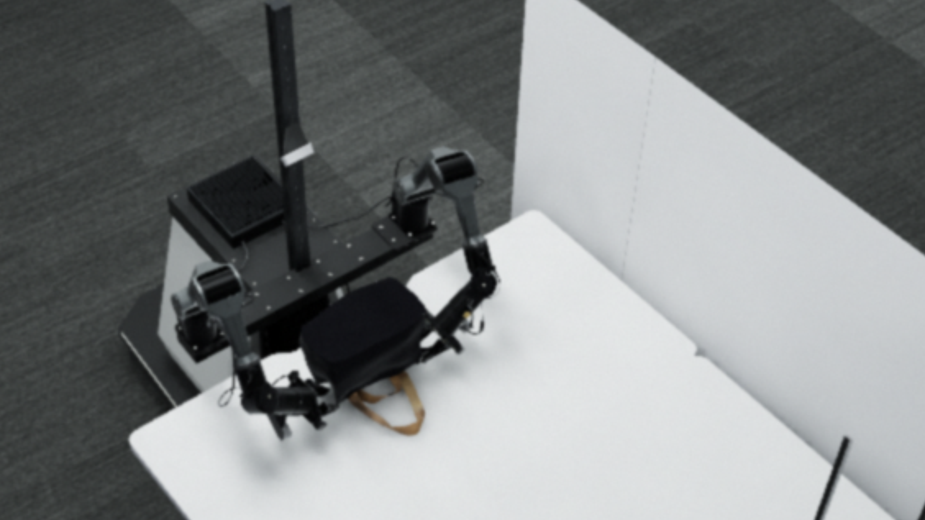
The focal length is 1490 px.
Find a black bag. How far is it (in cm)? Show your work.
Pixel: (359, 350)
Endpoints: (345, 295), (415, 434)
Size in the image = sqrt((415 - 345)^2 + (434 - 295)^2) = 156 px
True size: about 34.3 cm
Depth = focal length * true size / size in the image = 1490 * 34.3 / 156 = 327.6 cm
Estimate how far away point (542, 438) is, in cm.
327.7
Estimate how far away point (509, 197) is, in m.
4.849
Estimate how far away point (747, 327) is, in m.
3.279
